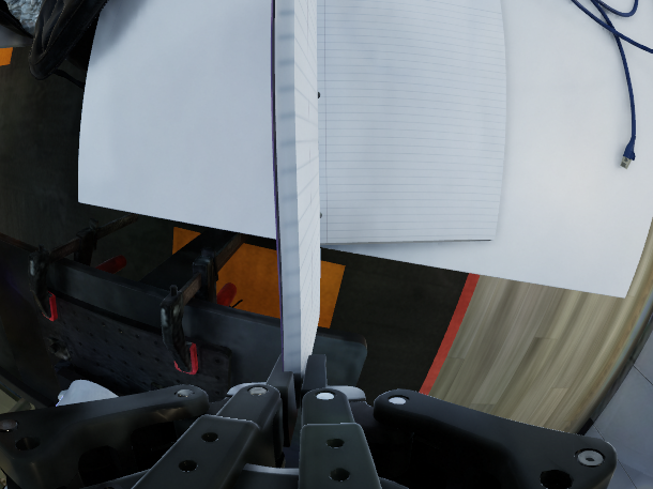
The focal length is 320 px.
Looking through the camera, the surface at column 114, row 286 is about 31.2 cm away.
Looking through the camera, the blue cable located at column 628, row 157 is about 25.5 cm away.
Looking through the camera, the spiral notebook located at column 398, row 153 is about 27.7 cm away.
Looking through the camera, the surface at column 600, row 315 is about 112.0 cm away.
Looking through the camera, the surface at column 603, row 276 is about 31.6 cm away.
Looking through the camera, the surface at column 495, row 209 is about 29.2 cm away.
